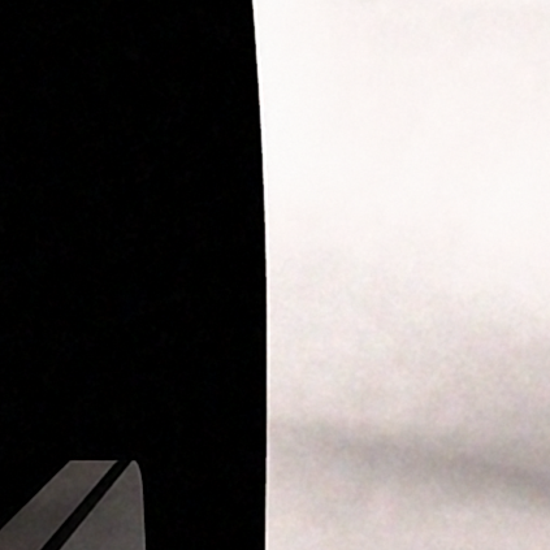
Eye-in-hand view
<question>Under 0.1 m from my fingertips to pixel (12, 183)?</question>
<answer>Yes</answer>
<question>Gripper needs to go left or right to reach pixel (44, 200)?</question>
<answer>Left</answer>
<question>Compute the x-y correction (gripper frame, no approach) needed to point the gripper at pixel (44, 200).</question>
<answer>59 mm to the left / 37 mm up</answer>
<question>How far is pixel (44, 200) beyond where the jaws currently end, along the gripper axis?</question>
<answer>~19 mm</answer>
